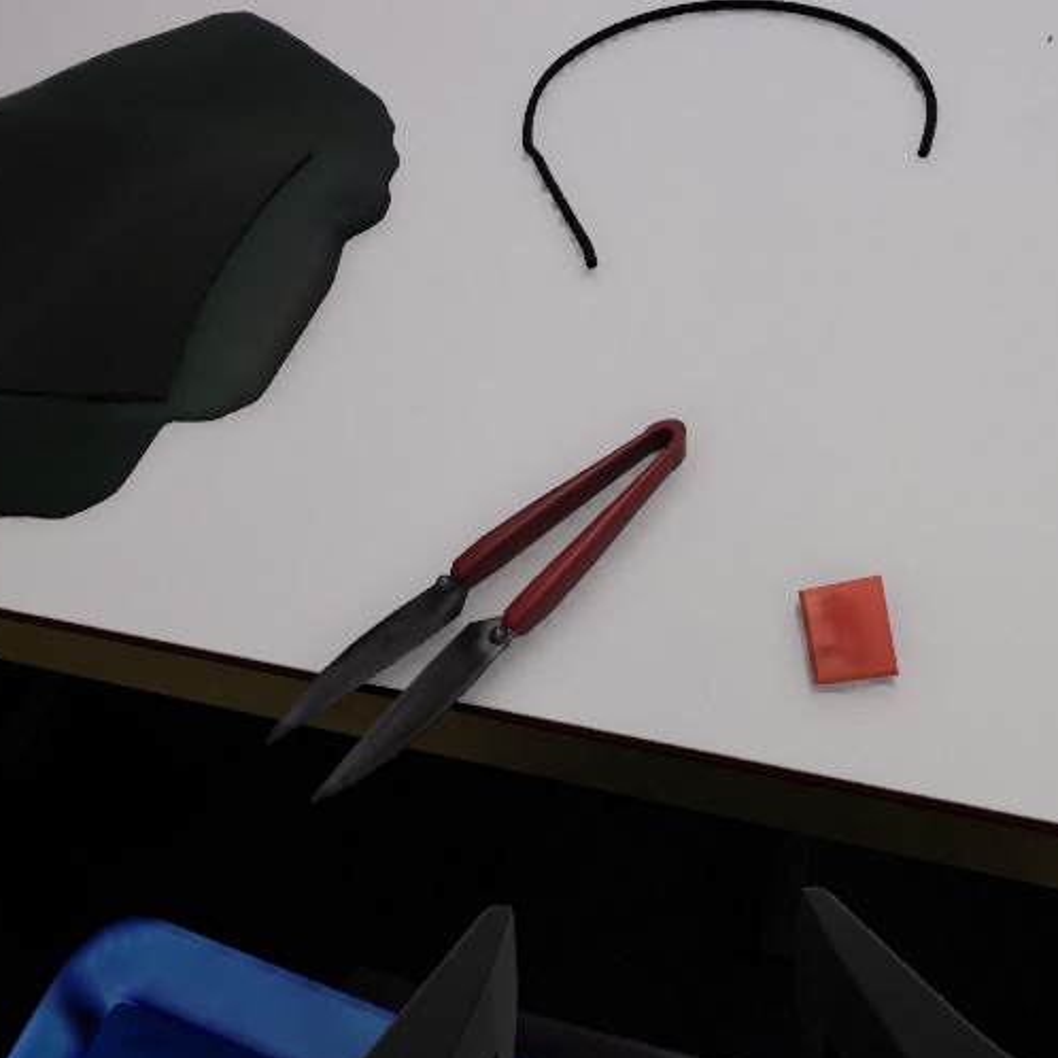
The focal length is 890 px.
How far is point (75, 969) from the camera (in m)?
0.24
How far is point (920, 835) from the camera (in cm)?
18.1
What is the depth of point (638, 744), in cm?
17.7
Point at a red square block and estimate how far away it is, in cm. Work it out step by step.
Location: (842, 619)
Opposite edges: (839, 582), (856, 679)
Apparent span = sqrt((856 - 839)^2 + (679 - 582)^2) = 98 px
True span ≈ 2.1 cm
Depth = focal length * true span / apparent span = 890 * 2.1 / 98 = 19.1 cm
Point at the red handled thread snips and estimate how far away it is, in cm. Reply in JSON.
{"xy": [566, 572], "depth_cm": 18.9}
